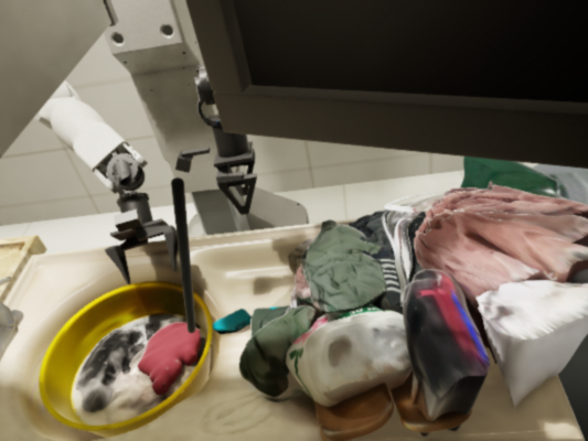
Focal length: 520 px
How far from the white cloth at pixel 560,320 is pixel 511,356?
Around 3.1 inches.
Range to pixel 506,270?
About 28.1 inches from the camera.
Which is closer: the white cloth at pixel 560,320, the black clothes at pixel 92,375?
It's the white cloth.
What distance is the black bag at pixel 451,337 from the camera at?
I'd say 24.1 inches.
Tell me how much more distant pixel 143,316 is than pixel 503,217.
My estimate is 14.3 inches.
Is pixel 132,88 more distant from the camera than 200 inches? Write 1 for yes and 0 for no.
0
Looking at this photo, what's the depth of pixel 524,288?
About 27.3 inches from the camera.
